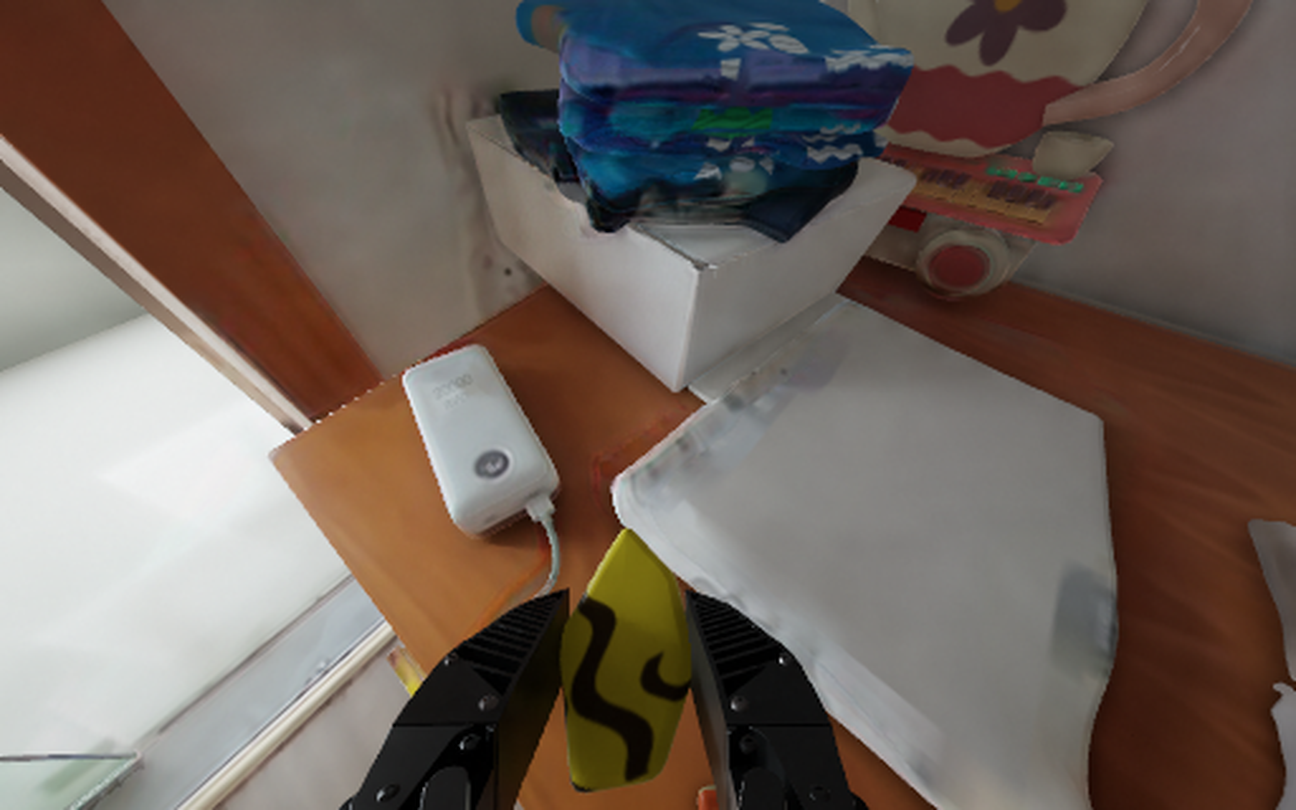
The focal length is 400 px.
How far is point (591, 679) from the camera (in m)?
0.125
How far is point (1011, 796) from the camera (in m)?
0.168
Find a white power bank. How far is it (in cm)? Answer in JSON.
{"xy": [461, 391], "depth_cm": 30.2}
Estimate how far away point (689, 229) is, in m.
0.260
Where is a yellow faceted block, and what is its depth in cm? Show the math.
Position in the image: (621, 715)
Endpoints: (560, 664), (690, 654)
Size in pixels = √((690 - 560)² + (664 - 654)²) = 130 px
True size ≈ 4.2 cm
Depth = focal length · true size / size in pixels = 400 · 4.2 / 130 = 12.9 cm
